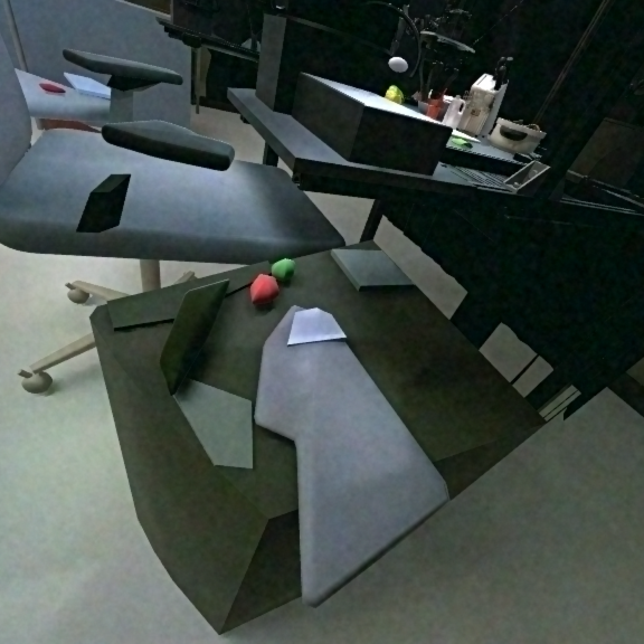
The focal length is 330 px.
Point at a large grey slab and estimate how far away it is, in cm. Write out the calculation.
Pixel: (347, 485)
Edge pixels: (259, 374), (383, 556)
Apparent size = √((383 − 259)² + (556 − 374)²) = 220 px
Physical size ≈ 17.6 cm
Distance = focal length × physical size ÷ apparent size = 330 × 17.6 ÷ 220 = 26.4 cm
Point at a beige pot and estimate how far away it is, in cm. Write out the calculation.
Pixel: (517, 138)
Edge pixels: (493, 131), (537, 146)
Apparent size = √((537 − 493)² + (146 − 131)²) = 46 px
Physical size ≈ 10.8 cm
Distance = focal length × physical size ÷ apparent size = 330 × 10.8 ÷ 46 = 77.5 cm
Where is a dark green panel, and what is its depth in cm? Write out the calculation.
Pixel: (182, 340)
Edge pixels: (172, 326), (206, 340)
Apparent size = √((206 − 172)² + (340 − 326)²) = 37 px
Physical size ≈ 3.6 cm
Distance = focal length × physical size ÷ apparent size = 330 × 3.6 ÷ 37 = 32.1 cm
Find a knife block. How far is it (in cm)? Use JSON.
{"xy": [474, 123], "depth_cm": 90.1}
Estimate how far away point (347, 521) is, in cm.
23.7
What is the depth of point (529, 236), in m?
0.350
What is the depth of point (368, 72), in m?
0.282
